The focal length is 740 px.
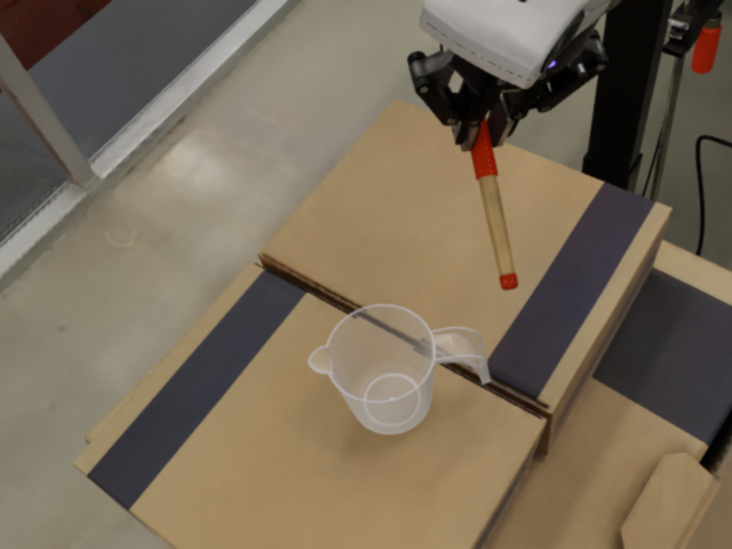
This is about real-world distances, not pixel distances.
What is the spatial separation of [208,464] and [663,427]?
1.369 feet

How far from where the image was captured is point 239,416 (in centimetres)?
63.3

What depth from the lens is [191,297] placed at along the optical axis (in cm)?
159.9

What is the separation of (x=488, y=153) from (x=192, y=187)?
4.396 ft

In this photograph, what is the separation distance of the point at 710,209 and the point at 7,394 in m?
1.494

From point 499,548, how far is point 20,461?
1124 mm

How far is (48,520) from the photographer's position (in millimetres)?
1371

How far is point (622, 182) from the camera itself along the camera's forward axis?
1.116 metres

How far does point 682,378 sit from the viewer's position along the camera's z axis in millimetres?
716

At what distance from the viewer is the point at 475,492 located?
0.569 m

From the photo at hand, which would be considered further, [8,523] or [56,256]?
[56,256]

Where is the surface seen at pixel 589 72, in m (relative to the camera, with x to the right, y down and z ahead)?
(0.144, -0.130, 0.474)

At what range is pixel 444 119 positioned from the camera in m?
0.492

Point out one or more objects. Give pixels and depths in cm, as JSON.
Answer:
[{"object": "clear plastic cup", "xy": [392, 360], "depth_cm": 63.5}, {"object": "marker", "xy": [507, 280], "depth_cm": 53.4}]

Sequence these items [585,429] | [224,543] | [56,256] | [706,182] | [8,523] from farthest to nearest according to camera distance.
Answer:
[56,256]
[706,182]
[8,523]
[585,429]
[224,543]

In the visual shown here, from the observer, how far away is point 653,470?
26.48 inches

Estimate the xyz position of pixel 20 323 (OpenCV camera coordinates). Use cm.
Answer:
(-75.4, 10.6, 163.3)

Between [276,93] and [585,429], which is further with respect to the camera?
[276,93]
